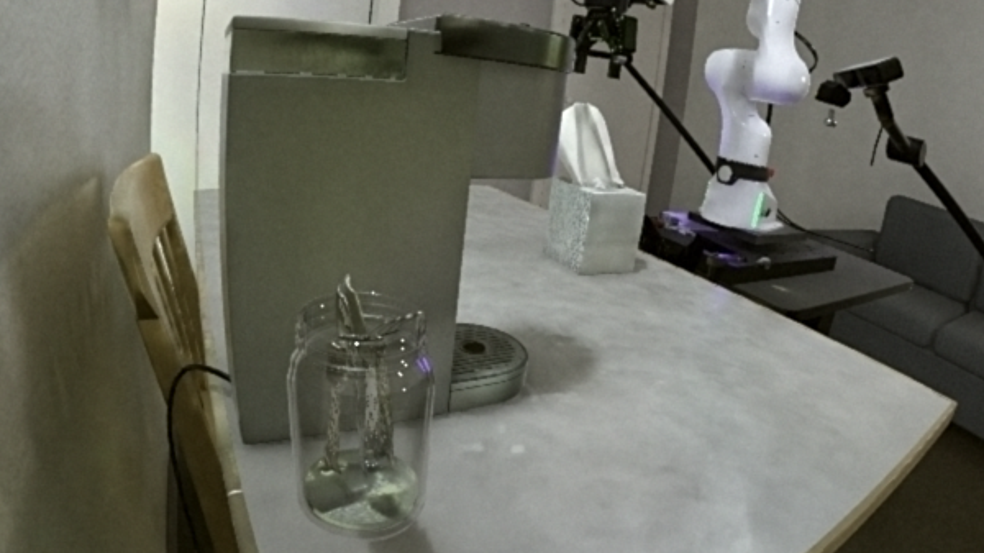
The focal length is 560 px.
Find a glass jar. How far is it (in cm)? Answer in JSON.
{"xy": [340, 419], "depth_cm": 26.8}
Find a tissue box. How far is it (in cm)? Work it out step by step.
Position in the image: (581, 222)
Endpoints: (586, 275), (600, 180)
Apparent span = sqrt((600 - 586)^2 + (275 - 180)^2) = 96 px
Physical span ≈ 14.6 cm
Distance from the camera = focal length * physical span / apparent span = 560 * 14.6 / 96 = 85.2 cm
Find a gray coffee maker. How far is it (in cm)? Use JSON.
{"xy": [355, 155], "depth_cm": 34.3}
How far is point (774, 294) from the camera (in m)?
0.963
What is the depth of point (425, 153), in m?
0.366
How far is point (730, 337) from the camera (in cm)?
66.2
